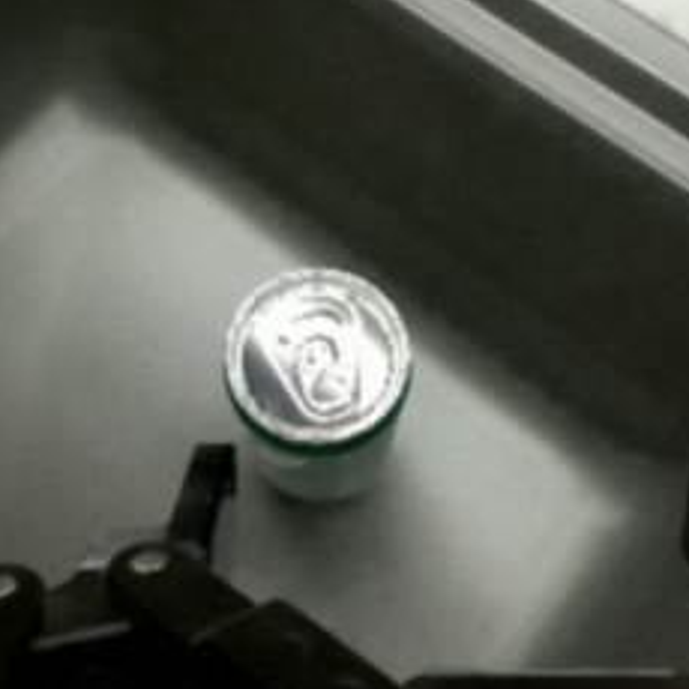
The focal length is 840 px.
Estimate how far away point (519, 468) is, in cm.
34.0
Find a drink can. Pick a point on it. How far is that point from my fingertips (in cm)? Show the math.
Where the fingertips would meet: at (451, 465), depth ≈ 17.1 cm
Drink can: at (304, 360), depth ≈ 24.7 cm
Ahead = object depth − fingertip depth = 24.7 − 17.1 = 7.6 cm
Right of the fingertips ≈ -3.2 cm
Down from the fingertips ≈ -2.2 cm
Straight-line distance = √(ahead² + right² + down²) = √(7.6² + (-3.2)² + (-2.2)²) = 8.5 cm
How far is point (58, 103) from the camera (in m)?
0.382
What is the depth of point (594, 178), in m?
0.262
